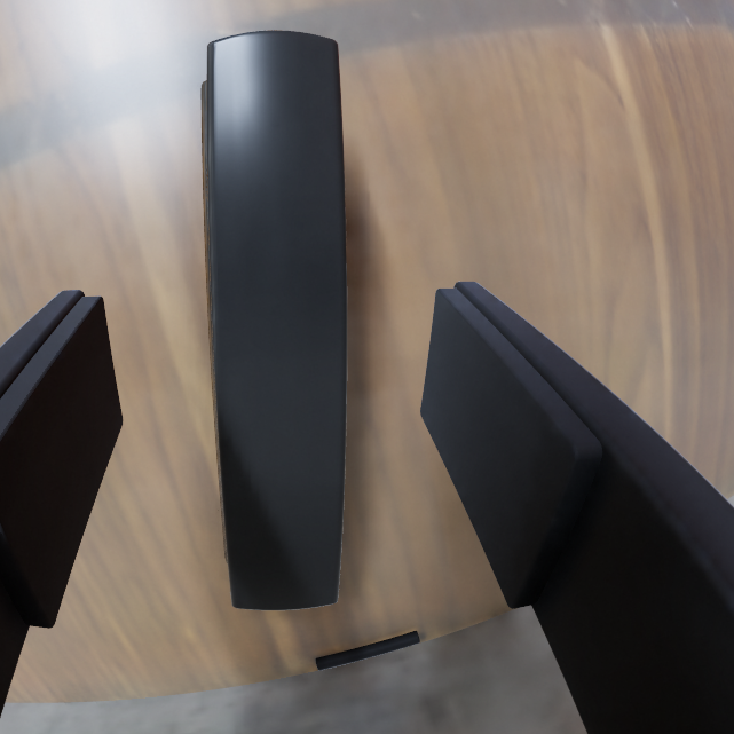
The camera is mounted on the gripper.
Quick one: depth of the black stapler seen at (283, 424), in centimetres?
10.6cm
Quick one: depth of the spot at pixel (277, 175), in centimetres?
8.9cm
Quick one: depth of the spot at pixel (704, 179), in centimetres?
17.3cm
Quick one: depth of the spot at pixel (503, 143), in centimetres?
15.4cm
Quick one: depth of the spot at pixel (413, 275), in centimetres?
15.8cm
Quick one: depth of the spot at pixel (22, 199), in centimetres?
12.7cm
